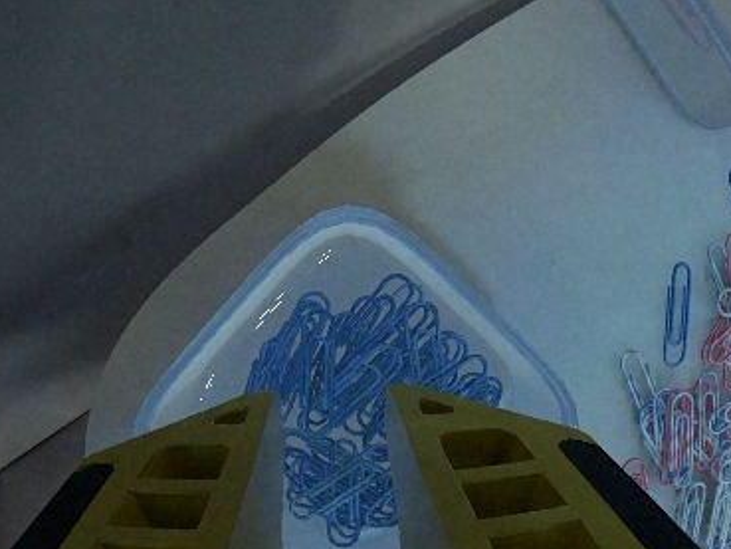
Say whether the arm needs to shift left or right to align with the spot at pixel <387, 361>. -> right
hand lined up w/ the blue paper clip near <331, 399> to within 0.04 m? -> yep
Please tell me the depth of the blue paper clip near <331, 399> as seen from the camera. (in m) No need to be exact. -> 0.13 m
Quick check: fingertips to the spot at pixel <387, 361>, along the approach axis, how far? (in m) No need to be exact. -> 0.03 m
